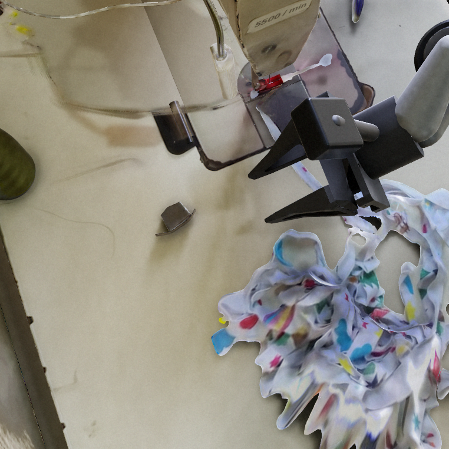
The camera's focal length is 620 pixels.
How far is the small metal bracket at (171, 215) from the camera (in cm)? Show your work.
Physical size ≈ 2.4 cm
Endpoints: (166, 208), (179, 227)
Apparent size = √((179 - 166)² + (227 - 208)²) = 23 px
Distance from the camera = focal length · physical size / apparent size = 620 · 2.4 / 23 = 64.7 cm
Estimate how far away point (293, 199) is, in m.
0.620
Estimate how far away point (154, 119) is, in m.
0.657
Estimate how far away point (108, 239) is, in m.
0.631
